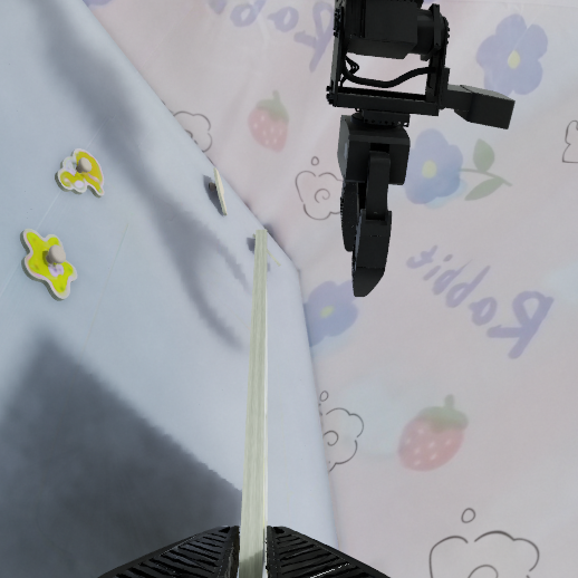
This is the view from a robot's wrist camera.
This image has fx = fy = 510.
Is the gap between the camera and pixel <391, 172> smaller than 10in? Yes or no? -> No
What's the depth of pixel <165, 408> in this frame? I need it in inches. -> It's roughly 14.3in from the lens.
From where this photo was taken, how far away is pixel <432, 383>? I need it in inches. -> 21.3in, roughly.
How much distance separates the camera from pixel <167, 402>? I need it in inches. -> It's 14.6in away.
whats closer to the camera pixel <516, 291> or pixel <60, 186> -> Pixel <60, 186> is closer to the camera.
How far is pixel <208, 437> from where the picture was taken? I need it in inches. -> 15.5in, roughly.
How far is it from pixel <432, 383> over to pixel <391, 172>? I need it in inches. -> Somewhere around 9.6in.
